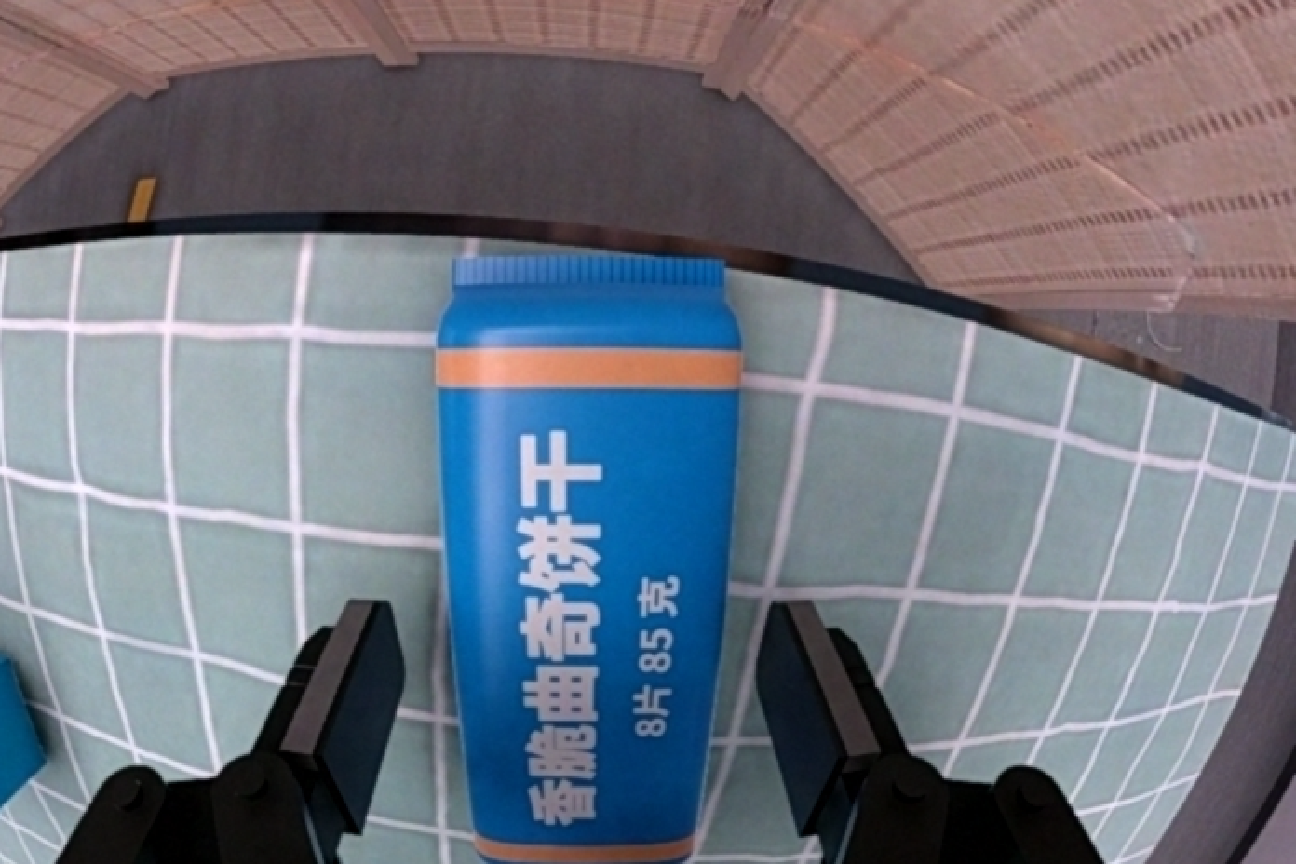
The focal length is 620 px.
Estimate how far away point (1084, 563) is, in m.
0.139
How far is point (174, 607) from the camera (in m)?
0.149
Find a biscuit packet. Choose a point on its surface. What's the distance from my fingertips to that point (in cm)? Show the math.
Where the fingertips would meet: at (579, 640), depth ~ 11.0 cm
Biscuit packet: at (561, 574), depth ~ 10.4 cm
Forward = object depth - fingertip depth = 10.4 - 11.0 = -0.6 cm
Right of the fingertips ~ -0.3 cm
Down from the fingertips ~ -1.3 cm
Straight-line distance = sqrt(forward**2 + right**2 + down**2) = sqrt((-0.6)**2 + (-0.3)**2 + (-1.3)**2) = 1.5 cm
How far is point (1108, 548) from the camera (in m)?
0.138
